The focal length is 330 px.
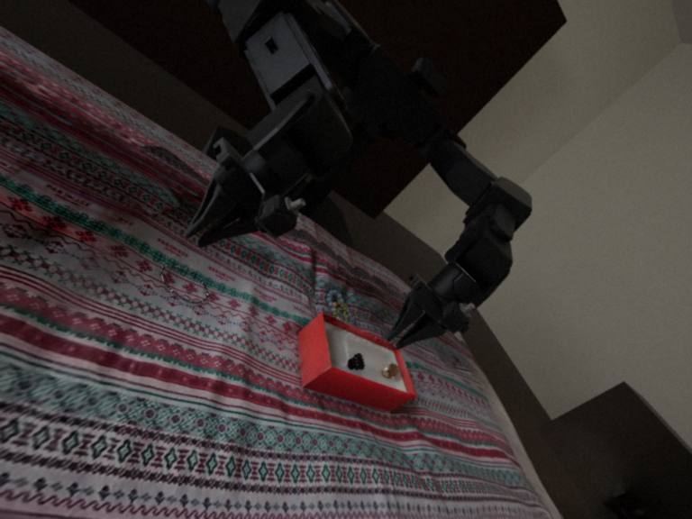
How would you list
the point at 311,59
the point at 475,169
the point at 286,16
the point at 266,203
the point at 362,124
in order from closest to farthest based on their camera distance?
1. the point at 266,203
2. the point at 311,59
3. the point at 286,16
4. the point at 475,169
5. the point at 362,124

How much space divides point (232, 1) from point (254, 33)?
0.055 metres

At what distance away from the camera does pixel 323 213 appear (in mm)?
1318

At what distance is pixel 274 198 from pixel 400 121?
71.3 centimetres

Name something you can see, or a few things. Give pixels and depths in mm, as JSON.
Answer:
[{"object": "red box", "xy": [370, 388], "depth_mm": 476}]

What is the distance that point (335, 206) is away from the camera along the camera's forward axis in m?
1.482

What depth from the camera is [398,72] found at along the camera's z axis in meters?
0.816

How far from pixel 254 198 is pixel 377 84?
2.084 ft

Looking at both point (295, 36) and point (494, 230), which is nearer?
point (295, 36)

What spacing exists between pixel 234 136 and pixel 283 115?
102.3 cm

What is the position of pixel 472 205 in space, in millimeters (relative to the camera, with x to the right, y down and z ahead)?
(284, -120, 741)

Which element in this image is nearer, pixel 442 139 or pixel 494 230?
pixel 494 230

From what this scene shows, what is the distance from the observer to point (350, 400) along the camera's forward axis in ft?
1.620

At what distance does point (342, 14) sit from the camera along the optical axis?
0.713 m

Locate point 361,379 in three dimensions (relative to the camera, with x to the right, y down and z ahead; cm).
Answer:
(2.2, 16.5, 45.4)

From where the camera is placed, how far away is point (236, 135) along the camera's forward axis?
124.8cm

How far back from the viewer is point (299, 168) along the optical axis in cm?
33.4

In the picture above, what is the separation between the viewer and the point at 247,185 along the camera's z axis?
0.327 meters
